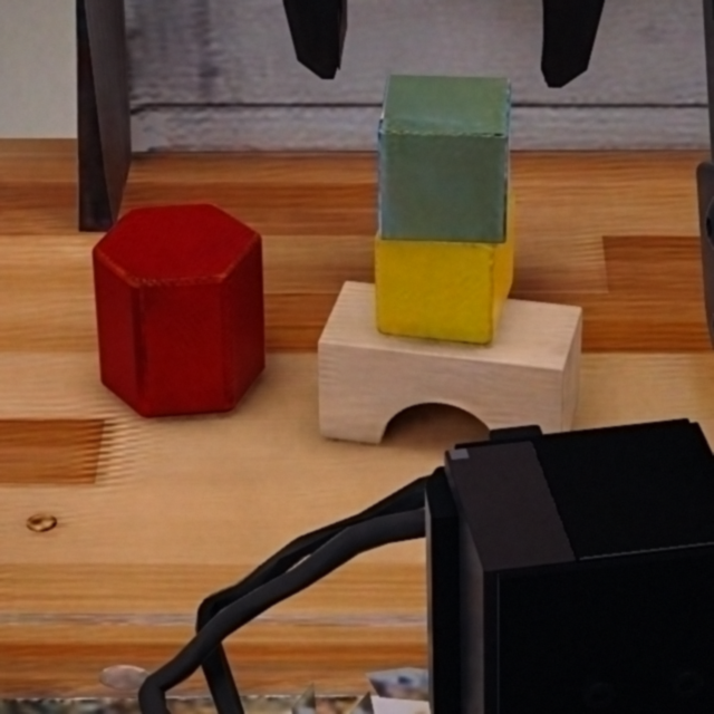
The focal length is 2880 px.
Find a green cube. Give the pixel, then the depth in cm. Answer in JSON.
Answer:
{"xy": [447, 166], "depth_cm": 67.1}

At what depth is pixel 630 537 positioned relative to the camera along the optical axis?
1.244ft

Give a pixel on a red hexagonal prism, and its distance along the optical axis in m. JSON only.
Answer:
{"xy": [181, 266], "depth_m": 0.708}

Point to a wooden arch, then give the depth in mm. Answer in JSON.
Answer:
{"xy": [540, 364], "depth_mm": 691}

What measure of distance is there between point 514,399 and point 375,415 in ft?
0.12

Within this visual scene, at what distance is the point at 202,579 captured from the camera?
66.9cm

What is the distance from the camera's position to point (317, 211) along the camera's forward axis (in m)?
0.81

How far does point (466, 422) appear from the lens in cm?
72.3

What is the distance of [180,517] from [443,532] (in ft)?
1.00

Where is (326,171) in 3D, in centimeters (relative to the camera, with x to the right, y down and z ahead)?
(-0.9, -5.4, 83.2)

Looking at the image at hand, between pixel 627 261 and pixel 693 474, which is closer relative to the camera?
pixel 693 474

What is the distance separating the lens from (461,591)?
395 mm

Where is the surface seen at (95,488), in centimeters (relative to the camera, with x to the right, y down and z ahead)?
(-6.4, 3.2, 70.0)

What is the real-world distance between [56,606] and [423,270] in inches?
4.67

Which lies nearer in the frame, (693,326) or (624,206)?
(693,326)

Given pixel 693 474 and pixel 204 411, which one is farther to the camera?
pixel 204 411

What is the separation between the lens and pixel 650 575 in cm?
37.6

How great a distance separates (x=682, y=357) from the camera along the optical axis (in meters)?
0.75

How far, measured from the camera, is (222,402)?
723 millimetres

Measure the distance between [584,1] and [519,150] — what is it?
0.430 ft
